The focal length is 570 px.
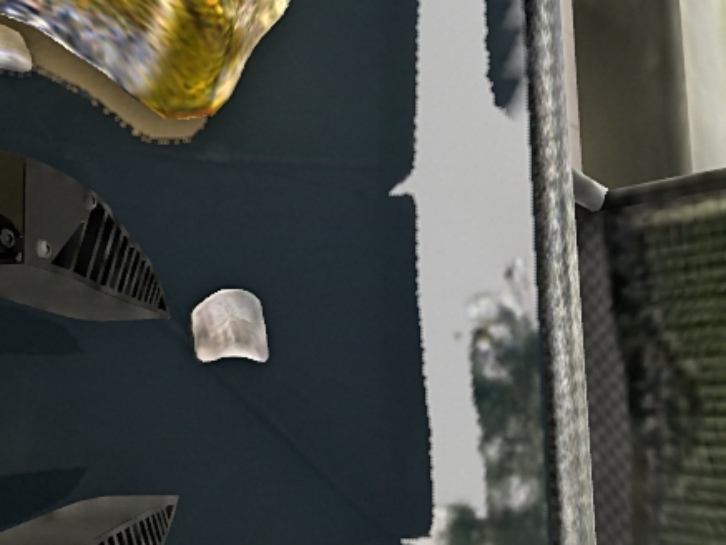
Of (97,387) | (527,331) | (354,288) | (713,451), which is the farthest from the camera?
(713,451)

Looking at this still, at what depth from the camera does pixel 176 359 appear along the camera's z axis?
0.24m

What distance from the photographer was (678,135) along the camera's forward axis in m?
1.59

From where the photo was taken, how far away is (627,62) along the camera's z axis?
5.785ft

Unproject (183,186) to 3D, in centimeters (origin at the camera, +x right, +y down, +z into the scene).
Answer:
(-7.5, -3.3, 25.9)

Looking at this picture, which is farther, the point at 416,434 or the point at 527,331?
the point at 527,331

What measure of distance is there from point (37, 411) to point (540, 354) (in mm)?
298

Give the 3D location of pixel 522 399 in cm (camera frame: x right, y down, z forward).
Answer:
(10.8, 8.8, 36.2)

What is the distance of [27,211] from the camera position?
122 millimetres

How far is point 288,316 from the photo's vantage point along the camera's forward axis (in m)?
0.27

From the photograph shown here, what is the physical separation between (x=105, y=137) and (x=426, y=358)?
188 mm

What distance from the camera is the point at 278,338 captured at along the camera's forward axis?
0.27 m

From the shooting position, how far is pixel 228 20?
0.868 ft

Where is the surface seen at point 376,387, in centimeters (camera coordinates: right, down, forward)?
(0.9, 6.4, 29.5)

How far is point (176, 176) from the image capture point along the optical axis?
10.16 inches

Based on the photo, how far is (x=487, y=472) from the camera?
0.33 metres

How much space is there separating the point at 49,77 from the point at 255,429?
0.524ft

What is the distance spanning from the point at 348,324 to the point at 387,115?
0.13 meters

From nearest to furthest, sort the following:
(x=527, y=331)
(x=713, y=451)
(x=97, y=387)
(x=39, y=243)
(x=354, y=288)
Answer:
(x=39, y=243), (x=97, y=387), (x=354, y=288), (x=527, y=331), (x=713, y=451)

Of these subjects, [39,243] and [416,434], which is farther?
[416,434]

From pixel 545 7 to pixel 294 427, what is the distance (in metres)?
0.38

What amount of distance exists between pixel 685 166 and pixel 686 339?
47.63 inches

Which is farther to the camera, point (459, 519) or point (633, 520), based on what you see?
point (633, 520)
